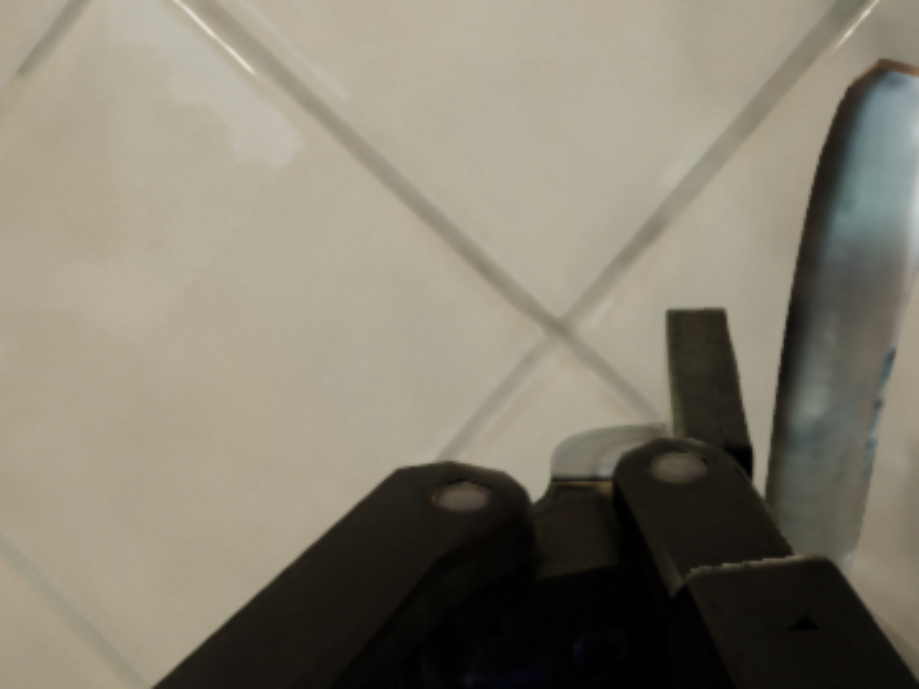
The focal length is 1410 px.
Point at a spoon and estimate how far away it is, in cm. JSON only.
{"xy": [904, 183], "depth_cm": 14.7}
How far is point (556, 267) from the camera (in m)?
0.252
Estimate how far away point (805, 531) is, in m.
0.171
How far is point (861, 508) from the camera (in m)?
0.168
